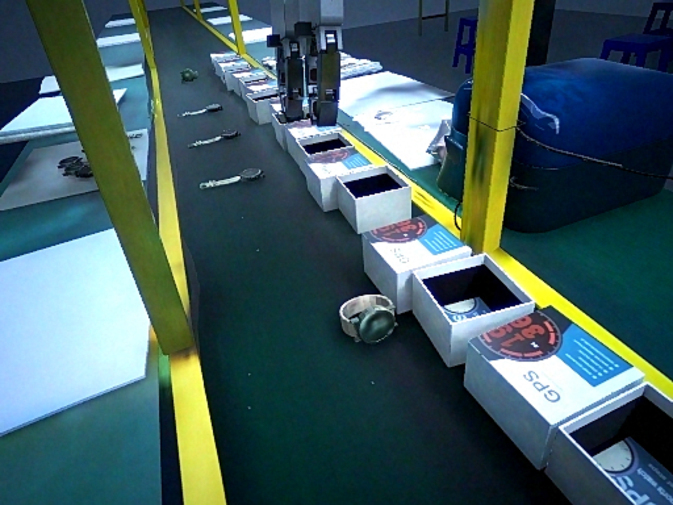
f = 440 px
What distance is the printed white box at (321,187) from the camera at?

Around 29.2 inches

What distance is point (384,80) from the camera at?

Around 56.6 inches

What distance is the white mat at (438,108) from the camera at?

Around 45.5 inches

